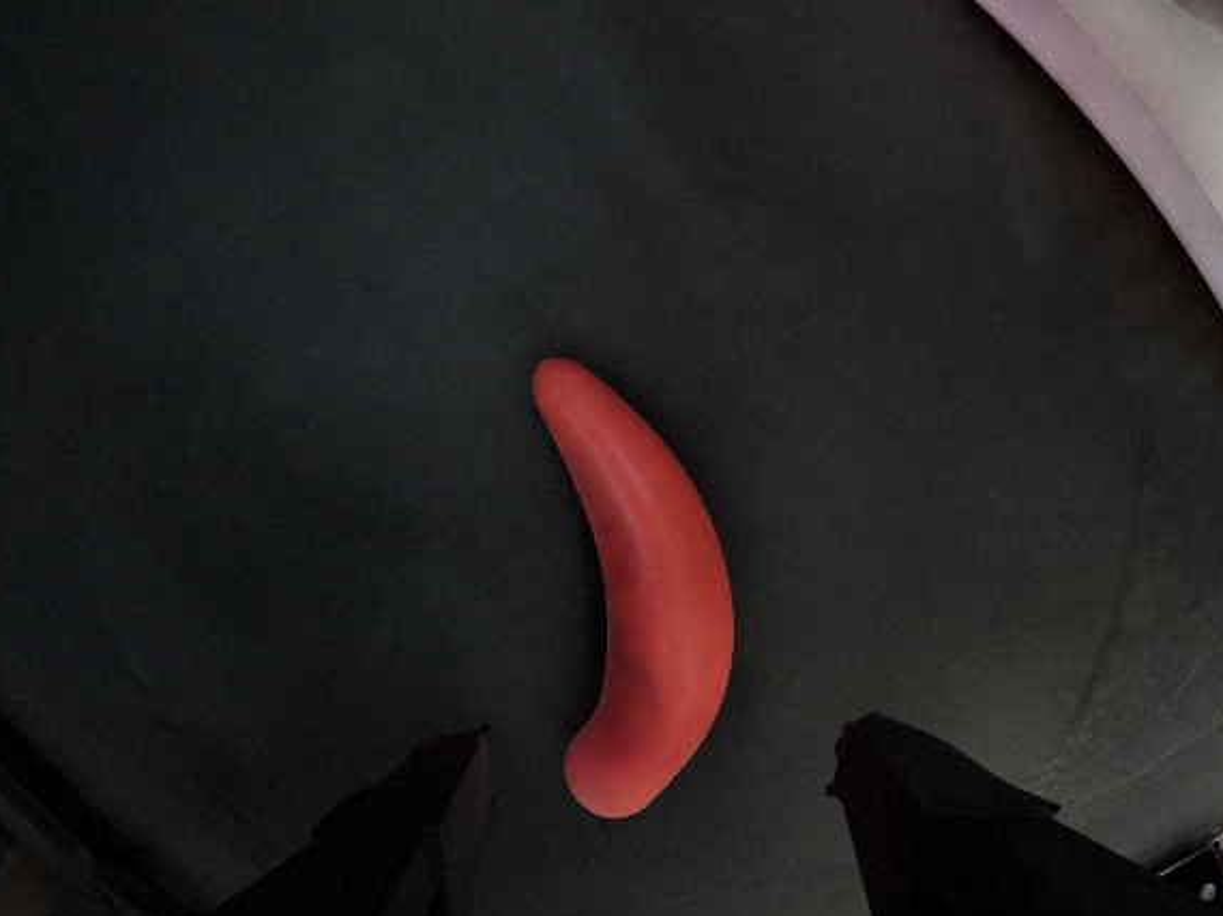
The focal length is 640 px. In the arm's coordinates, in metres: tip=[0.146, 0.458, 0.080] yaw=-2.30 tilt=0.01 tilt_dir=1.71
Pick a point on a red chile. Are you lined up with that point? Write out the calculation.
Red chile: at (664, 678)
Where the gripper would land: (661, 682)
Error right in the image ≈ 0.000 m
Error up in the image ≈ 0.001 m
Image right, in the arm's axes = (cos(yaw), sin(yaw)) = (cos(-2.30), sin(-2.30)) = (-0.666, -0.746)
Image up, in the arm's axes = (-sin(yaw), cos(yaw)) = (0.746, -0.666)
Move = error right × image right + error up × image up = 0.000 × (-0.666, -0.746) + 0.001 × (0.746, -0.666) = (0.001, -0.001) m
Target = tip + move = (0.146, 0.458) + (0.001, -0.001) = (0.147, 0.457) m
Length of the move = √(0.001² + (-0.001)²) = 0.001 m
Lined up (within 0.02 m)? 0.001 < 0.02, so yes
